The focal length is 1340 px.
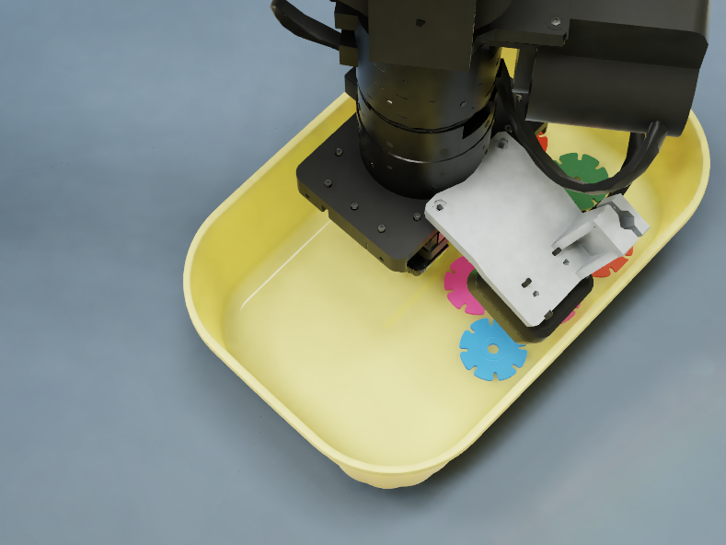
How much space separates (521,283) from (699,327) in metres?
0.15

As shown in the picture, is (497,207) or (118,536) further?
(118,536)

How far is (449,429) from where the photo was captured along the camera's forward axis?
646 mm

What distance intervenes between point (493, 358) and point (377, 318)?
0.201 feet

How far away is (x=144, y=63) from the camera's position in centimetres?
73.9

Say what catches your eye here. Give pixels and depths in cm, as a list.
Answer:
- blue snowflake block (493, 365): 65.7 cm

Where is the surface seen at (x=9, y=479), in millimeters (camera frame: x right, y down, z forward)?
(-172, 100, 640)

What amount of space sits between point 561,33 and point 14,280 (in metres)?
0.34

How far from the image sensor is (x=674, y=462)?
641 mm

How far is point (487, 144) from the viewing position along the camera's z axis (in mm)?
575

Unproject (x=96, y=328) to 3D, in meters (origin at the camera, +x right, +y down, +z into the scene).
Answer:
(-0.135, 0.028, 0.673)

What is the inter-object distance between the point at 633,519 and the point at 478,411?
0.09 m

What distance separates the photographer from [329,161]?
1.937 feet

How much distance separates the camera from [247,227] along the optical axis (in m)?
0.65

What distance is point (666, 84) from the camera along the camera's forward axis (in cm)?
48.8

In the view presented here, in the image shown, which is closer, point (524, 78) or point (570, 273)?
point (524, 78)

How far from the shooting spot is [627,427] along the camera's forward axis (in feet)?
2.13

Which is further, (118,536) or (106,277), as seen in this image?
(106,277)
